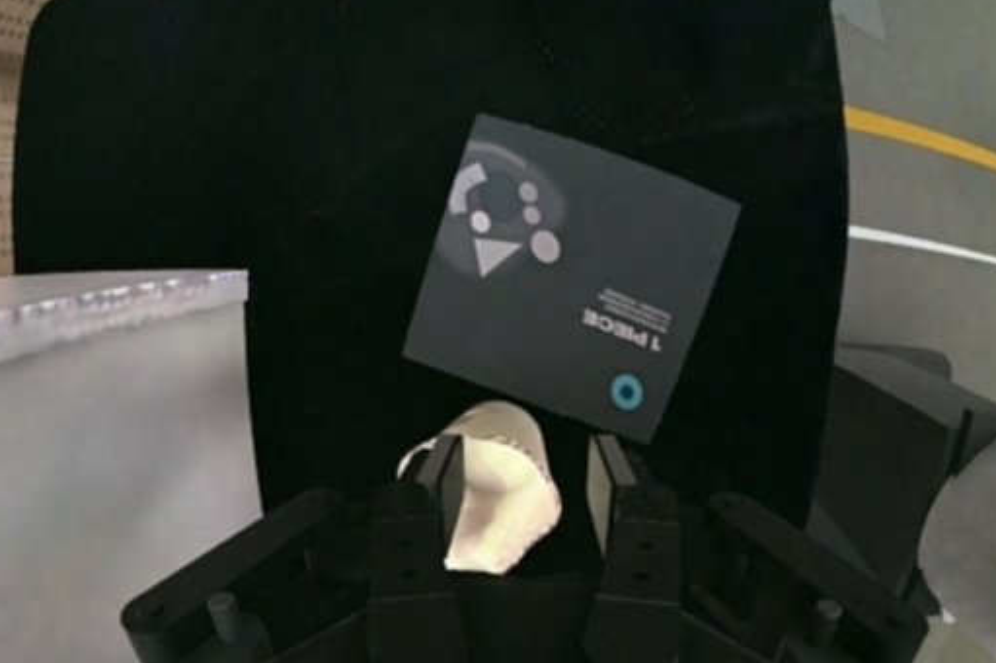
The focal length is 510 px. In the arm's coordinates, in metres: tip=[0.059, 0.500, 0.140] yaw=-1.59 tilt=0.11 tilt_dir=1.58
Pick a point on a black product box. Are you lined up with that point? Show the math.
Black product box: at (546, 295)
Spot straight below the gripper: (555, 366)
Gap right in the image ≈ 0.001 m
Gap up in the image ≈ 0.047 m
Image right, in the arm's axes = (cos(yaw), sin(yaw)) = (cos(-1.59), sin(-1.59)) = (-0.019, -1.000)
Image up, in the arm's axes = (-sin(yaw), cos(yaw)) = (1.000, -0.019)
Move = gap right × image right + gap up × image up = 0.001 × (-0.019, -1.000) + 0.047 × (1.000, -0.019) = (0.047, -0.002) m
Goal = tip + move = (0.059, 0.500) + (0.047, -0.002) = (0.106, 0.498) m
Length of the move = √(0.047² + (-0.002)²) = 0.047 m
Lined up (within 0.02 m)? 0.047 ≥ 0.02, so no
